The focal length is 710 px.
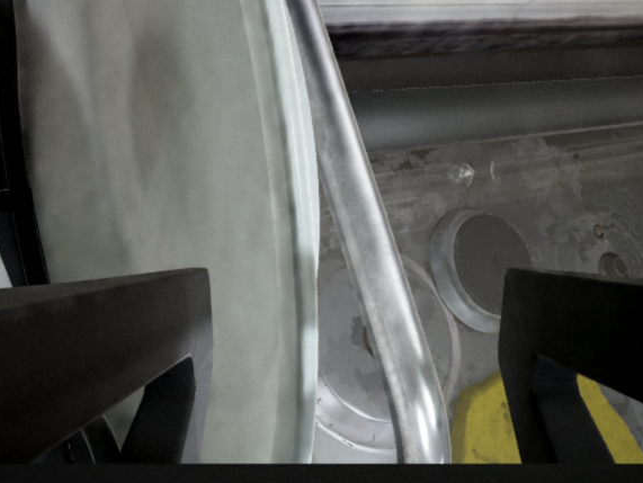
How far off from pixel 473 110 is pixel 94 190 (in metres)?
0.327

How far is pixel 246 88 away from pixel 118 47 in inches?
3.77

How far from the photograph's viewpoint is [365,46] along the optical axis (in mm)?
553

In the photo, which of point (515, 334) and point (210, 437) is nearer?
point (515, 334)

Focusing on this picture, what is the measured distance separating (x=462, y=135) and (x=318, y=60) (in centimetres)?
31.6

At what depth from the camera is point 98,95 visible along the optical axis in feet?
0.848

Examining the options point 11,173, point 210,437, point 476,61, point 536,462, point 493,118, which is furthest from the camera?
point 476,61

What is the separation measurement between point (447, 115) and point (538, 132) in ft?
0.288

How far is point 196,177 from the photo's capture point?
18.6 cm

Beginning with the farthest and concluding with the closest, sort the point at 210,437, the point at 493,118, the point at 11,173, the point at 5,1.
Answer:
the point at 493,118 → the point at 11,173 → the point at 5,1 → the point at 210,437

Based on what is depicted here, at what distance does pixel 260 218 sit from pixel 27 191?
18.0 centimetres

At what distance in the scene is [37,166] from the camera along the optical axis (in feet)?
0.951

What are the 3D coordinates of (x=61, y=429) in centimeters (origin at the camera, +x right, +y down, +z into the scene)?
(-1.7, 1.2, 4.7)

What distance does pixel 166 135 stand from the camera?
20.1 centimetres

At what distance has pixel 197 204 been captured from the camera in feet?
0.619

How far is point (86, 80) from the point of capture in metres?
0.263

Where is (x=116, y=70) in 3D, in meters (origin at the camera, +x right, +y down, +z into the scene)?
(-0.067, -0.056, 0.233)

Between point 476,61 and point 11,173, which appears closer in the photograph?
point 11,173

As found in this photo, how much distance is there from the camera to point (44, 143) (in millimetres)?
286

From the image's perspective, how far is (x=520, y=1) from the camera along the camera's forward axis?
570mm

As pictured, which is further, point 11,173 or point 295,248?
point 11,173

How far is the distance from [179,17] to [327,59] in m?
0.053

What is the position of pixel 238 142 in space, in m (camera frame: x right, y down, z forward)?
(-0.019, -0.022, 0.158)
